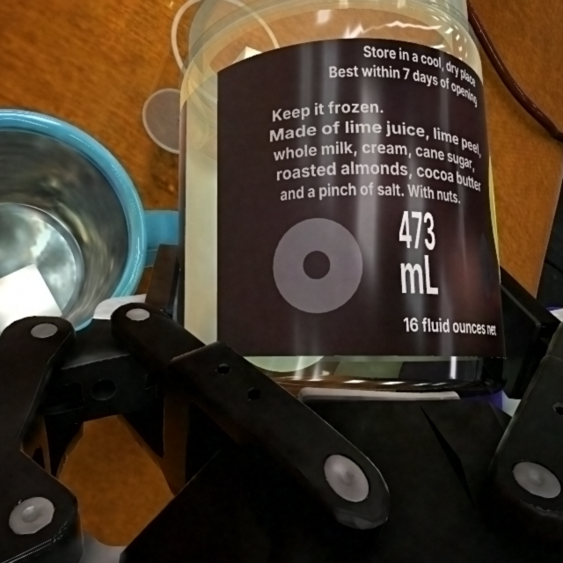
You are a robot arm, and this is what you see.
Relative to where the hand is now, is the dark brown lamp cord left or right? Right
